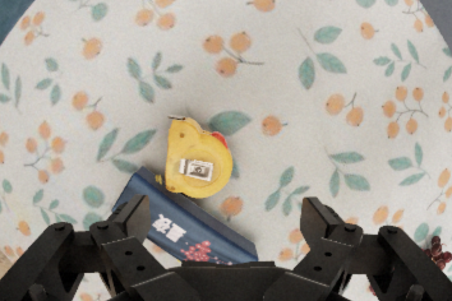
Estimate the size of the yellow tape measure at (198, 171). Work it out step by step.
Real size ~ 6.9 cm
Opposite edges: (197, 197), (200, 127)
Size in pixels = sqrt((200 - 197)**2 + (197 - 127)**2) = 70 px
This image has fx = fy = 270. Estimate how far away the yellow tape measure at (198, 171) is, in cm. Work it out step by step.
Distance = focal length * real size / size in pixels = 270 * 6.9 / 70 = 26.6 cm
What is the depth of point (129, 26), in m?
0.262
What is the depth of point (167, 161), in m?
0.248
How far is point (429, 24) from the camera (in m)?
0.269
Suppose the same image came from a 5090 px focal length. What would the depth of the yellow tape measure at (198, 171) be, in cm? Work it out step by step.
Distance = focal length * real size / size in pixels = 5090 * 6.9 / 70 = 501.7 cm
